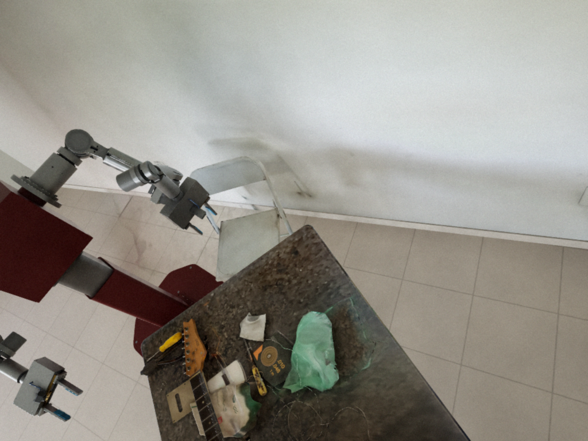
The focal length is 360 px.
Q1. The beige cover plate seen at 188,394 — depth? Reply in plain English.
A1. From the look of it, the beige cover plate seen at 188,394 is 1087 mm from the camera.

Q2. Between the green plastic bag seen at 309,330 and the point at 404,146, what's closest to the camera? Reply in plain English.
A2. Depth-wise, of the green plastic bag seen at 309,330 and the point at 404,146, the nearer is the green plastic bag seen at 309,330.

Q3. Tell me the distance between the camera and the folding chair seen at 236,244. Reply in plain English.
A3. The z-distance from the camera to the folding chair seen at 236,244 is 1759 mm.

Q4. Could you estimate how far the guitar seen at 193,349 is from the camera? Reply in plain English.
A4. Relative to the camera, the guitar seen at 193,349 sits at a depth of 1113 mm.

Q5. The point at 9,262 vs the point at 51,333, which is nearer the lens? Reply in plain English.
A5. Weighing the point at 9,262 against the point at 51,333 for camera distance, the nearer is the point at 9,262.

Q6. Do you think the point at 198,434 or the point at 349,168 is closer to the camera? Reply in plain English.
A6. Looking at the point at 198,434 and the point at 349,168, the camera sits closer to the point at 198,434.

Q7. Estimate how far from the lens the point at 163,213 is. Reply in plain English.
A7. The camera depth at the point at 163,213 is 1083 mm.

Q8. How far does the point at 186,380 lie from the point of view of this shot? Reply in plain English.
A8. In camera coordinates, the point at 186,380 has a depth of 1116 mm.

